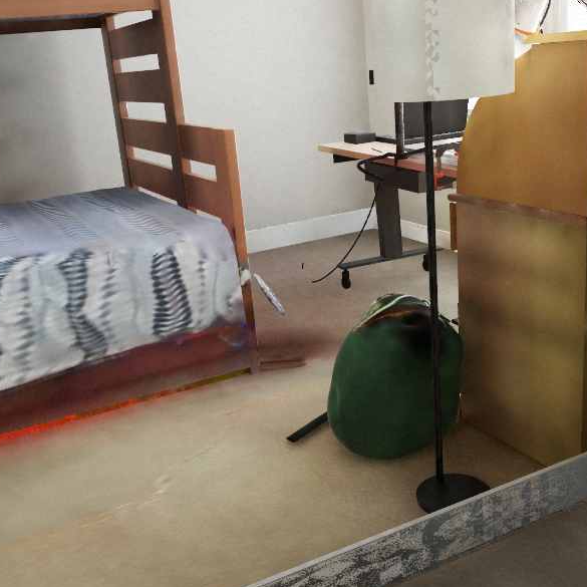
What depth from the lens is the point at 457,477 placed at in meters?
2.077

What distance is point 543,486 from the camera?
6.092ft

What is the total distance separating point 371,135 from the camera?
144.95 inches

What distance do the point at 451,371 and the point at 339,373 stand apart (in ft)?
1.072

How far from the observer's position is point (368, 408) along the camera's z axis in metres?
2.159

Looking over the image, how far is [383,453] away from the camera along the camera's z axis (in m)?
2.202

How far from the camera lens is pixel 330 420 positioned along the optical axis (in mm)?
2305

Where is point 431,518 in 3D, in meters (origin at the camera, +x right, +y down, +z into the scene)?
(0.311, 0.504, 1.712)

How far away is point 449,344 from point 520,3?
1.296m

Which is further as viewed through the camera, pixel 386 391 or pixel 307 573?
pixel 386 391

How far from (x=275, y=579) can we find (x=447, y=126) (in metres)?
2.552

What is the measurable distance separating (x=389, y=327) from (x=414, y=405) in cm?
23.8

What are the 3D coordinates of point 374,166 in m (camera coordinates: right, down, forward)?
(0.375, -0.588, 3.521)

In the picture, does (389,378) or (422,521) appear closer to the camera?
(422,521)

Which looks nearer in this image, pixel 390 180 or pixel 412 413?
pixel 412 413

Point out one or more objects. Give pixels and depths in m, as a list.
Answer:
- dark green bag (398, 346): 2.175 m

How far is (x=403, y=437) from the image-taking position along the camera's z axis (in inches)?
86.20

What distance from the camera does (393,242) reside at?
3.914 m
